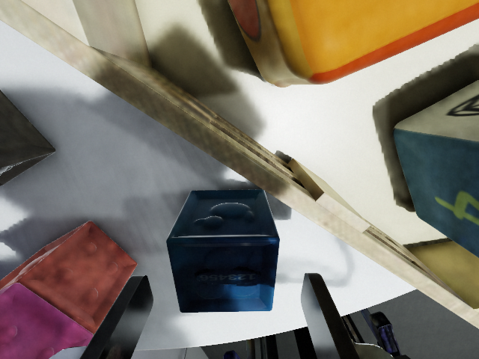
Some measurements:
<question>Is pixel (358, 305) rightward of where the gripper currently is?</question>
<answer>Yes</answer>
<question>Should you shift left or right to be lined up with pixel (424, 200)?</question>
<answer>Right</answer>
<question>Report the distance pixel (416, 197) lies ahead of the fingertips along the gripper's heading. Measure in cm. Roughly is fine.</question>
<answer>4 centimetres</answer>
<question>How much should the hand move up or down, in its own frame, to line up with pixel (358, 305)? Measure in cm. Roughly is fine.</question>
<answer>11 centimetres down</answer>
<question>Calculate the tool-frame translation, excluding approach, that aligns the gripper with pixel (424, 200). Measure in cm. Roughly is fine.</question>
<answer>12 centimetres to the right and 3 centimetres up</answer>
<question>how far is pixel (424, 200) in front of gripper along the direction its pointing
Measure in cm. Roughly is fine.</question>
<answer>3 centimetres</answer>
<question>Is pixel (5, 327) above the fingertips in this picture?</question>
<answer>No</answer>
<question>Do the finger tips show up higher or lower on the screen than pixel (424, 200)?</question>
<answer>Lower</answer>
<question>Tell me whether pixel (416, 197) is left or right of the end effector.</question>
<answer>Right</answer>
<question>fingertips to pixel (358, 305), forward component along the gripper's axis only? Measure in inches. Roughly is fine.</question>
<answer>2 inches</answer>
